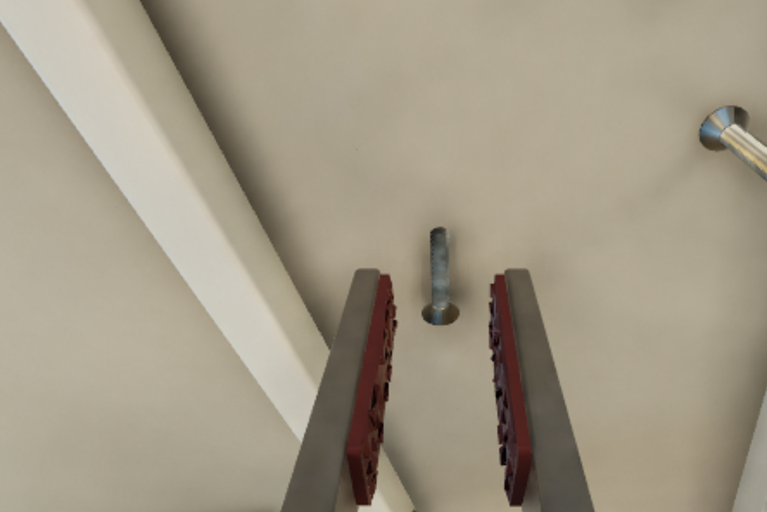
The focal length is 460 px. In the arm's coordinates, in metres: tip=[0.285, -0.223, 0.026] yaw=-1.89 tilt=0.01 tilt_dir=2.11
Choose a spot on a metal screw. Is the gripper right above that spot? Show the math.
Metal screw: at (437, 315)
Spot straight below the gripper: (443, 261)
Gap right in the picture ≈ -0.001 m
Gap up in the picture ≈ -0.015 m
Picture right, in the arm's axes = (cos(yaw), sin(yaw)) = (cos(-1.89), sin(-1.89)) = (-0.314, -0.949)
Picture up, in the arm's axes = (-sin(yaw), cos(yaw)) = (0.949, -0.314)
Move = gap right × picture right + gap up × picture up = -0.001 × (-0.314, -0.949) + (-0.015) × (0.949, -0.314) = (-0.014, 0.006) m
New position = tip + move = (0.285, -0.223) + (-0.014, 0.006) = (0.271, -0.217) m
Distance to move = √((-0.014)² + 0.006²) = 0.015 m
Lined up (within 0.02 m)? 0.015 < 0.02, so yes
